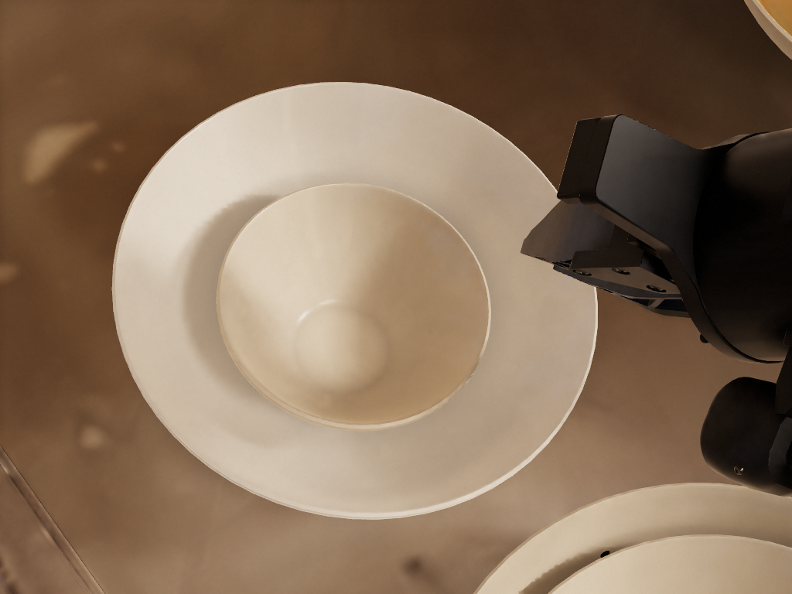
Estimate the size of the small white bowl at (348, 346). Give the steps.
Real size ≈ 10.0 cm
Edge pixels: (216, 307), (490, 307)
Apparent size = 490 - 216 = 274 px
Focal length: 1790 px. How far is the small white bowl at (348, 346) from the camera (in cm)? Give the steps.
Depth = focal length · real size / apparent size = 1790 · 10.0 / 274 = 65.3 cm
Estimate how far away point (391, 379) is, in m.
0.677
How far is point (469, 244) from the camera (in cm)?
69.3
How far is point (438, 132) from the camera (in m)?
0.684
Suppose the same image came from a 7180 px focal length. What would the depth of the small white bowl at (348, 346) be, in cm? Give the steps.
Depth = focal length · real size / apparent size = 7180 · 10.0 / 274 = 262.0 cm
